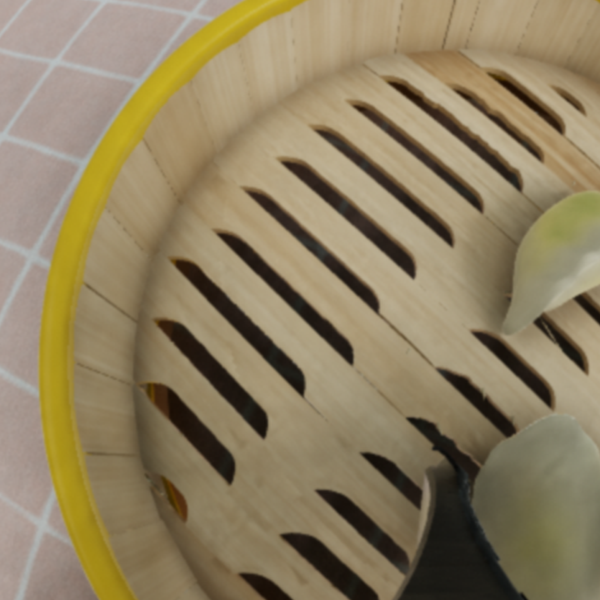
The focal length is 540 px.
The gap between the jaw tips and the pale green dumpling located at (587, 244) is about six centimetres.
Looking down the gripper's axis, the fingertips are behind the bamboo steamer located at (595, 68) by seven centimetres.
For the TCP to aim directly at the bamboo steamer located at (595, 68), the required in-plane correction is four centimetres to the right and eleven centimetres up.
The planar move that aligns the end effector with the surface at (280, 239) is six centimetres to the left and five centimetres up.
The along-axis distance from the fingertips to the surface at (280, 239) works out to four centimetres.
